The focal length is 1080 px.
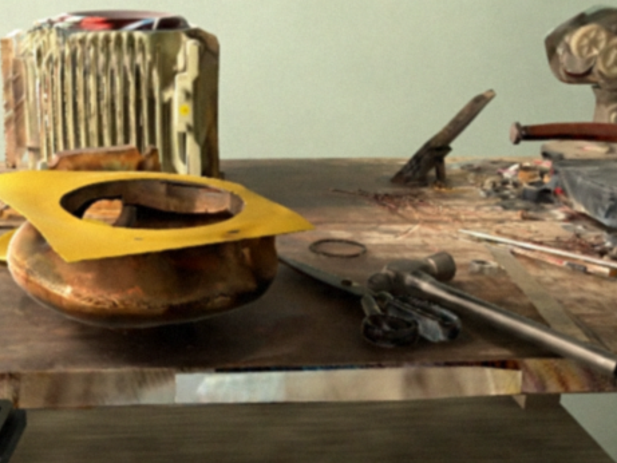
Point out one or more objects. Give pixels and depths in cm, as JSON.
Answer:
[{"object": "grey metal hammer", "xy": [420, 276], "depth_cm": 102.7}, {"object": "yellow sheet", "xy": [19, 189], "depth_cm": 92.5}, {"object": "black scissors", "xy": [402, 320], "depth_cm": 93.4}]

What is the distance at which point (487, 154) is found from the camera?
2.436m

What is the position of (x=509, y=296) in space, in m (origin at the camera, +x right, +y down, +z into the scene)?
(0.192, 0.063, 1.058)

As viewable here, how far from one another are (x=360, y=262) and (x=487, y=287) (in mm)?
137

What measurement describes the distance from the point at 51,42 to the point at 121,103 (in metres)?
0.110

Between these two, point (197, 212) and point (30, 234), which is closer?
point (30, 234)

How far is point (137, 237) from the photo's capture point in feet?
2.706

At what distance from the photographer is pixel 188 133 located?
4.100 feet

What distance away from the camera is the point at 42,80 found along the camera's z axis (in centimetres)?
123.4

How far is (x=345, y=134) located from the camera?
2.364m

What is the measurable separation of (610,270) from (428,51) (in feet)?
4.246

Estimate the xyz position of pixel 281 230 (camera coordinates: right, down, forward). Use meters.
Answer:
(-0.022, 0.000, 0.866)

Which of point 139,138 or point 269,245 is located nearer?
point 269,245

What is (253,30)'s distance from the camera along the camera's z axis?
2.266m

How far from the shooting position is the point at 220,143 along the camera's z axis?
2.318 m

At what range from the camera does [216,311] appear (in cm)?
85.0

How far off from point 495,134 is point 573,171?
114.7 centimetres
